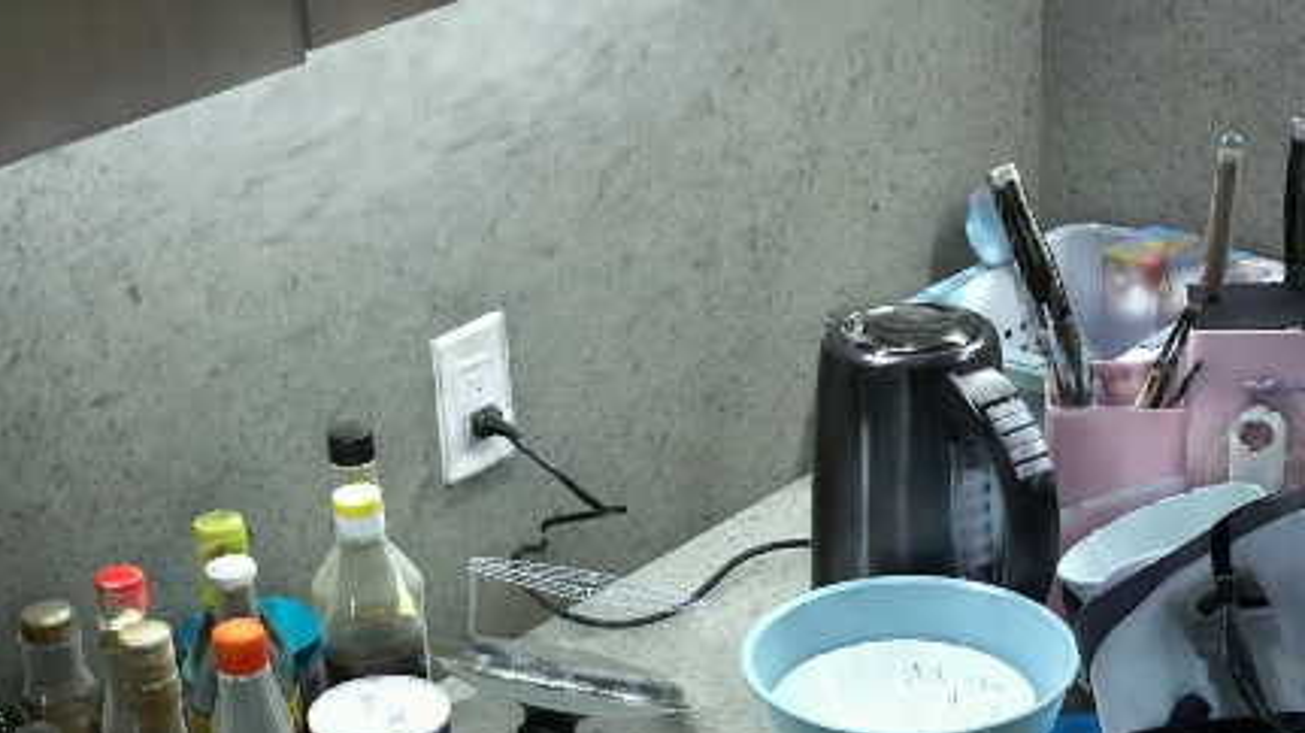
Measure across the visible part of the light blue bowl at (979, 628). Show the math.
Real size ≈ 19.7 cm
Edges: (753, 693), (1065, 693)
Size in the image = 1065 − 753 = 312 px
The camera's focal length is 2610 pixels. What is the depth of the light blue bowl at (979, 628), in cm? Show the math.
Distance from the camera = focal length × real size ÷ size in the image = 2610 × 19.7 ÷ 312 = 164.8 cm
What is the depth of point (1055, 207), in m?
2.354
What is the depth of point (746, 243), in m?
2.063
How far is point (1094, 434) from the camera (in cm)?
186.9
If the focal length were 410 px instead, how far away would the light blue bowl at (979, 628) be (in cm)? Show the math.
Distance from the camera = focal length × real size ÷ size in the image = 410 × 19.7 ÷ 312 = 25.9 cm
